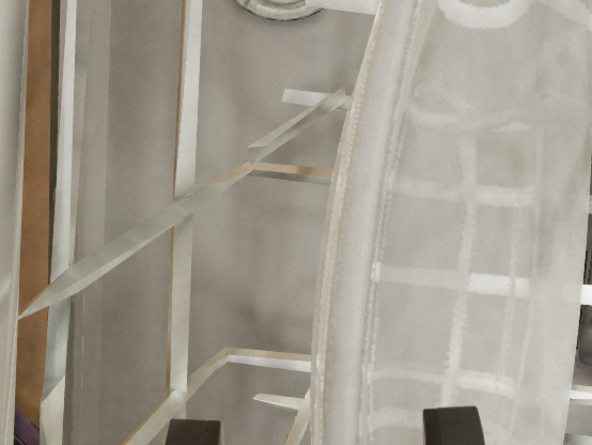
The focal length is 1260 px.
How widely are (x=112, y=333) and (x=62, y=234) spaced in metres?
0.54

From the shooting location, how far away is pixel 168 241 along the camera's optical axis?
2.584 feet

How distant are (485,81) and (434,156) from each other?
40 millimetres

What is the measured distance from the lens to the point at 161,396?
81.2cm

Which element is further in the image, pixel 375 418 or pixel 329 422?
pixel 375 418

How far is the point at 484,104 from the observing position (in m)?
0.26

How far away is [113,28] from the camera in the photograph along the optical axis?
733mm

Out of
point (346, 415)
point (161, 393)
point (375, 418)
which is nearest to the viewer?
point (346, 415)

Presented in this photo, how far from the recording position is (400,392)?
220 millimetres

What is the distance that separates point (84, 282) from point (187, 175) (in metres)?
0.07

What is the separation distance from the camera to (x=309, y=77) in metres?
0.75

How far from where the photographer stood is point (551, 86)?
0.31m

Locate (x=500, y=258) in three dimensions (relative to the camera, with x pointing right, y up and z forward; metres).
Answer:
(0.048, -0.008, 0.291)

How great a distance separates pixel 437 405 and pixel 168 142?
542 mm

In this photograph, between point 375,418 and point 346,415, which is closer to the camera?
point 346,415

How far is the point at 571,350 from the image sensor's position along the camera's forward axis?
1.129ft

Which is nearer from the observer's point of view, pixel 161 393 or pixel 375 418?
pixel 375 418

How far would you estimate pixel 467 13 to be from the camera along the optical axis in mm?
241

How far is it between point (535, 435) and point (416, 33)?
0.16m

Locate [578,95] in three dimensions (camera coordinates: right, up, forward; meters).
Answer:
(0.074, 0.033, 0.328)

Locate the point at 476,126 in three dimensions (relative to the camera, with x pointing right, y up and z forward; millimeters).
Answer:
(37, 20, 256)

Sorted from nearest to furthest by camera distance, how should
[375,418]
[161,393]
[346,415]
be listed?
[346,415]
[375,418]
[161,393]

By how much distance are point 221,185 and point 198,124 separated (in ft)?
1.42
